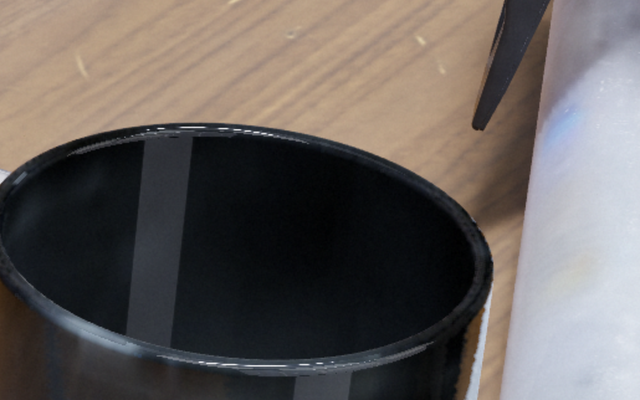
Going by depth from the camera, is the black cup at pixel (x=312, y=311) the nearer one relative to the spot at pixel (x=382, y=127)?
A) No B) Yes
B) Yes
Going by depth from the camera, is the spot at pixel (x=413, y=24) the nearer one relative to the spot at pixel (x=274, y=326)?
A) No B) Yes
A) No
Going by depth from the camera, is the spot at pixel (x=633, y=302) the nearer one relative to the spot at pixel (x=418, y=16)?
A) Yes B) No
A) Yes
Where along the depth axis is the spot at pixel (x=569, y=244), counting from the camera?
A) 17.7 centimeters B) 76.6 centimeters C) 36.8 centimeters D) 8.5 centimeters
B) 76.6 centimeters
If you stretched a string from the spot at pixel (x=418, y=16) straight to the black cup at pixel (x=312, y=311), how long would it be?
A) 30.5 centimeters B) 14.5 centimeters C) 3.3 centimeters D) 6.9 centimeters
A) 30.5 centimeters
At what distance from the camera does the spot at pixel (x=573, y=131) appear?
A) 131.7 centimeters B) 50.9 centimeters C) 81.9 centimeters
C) 81.9 centimeters
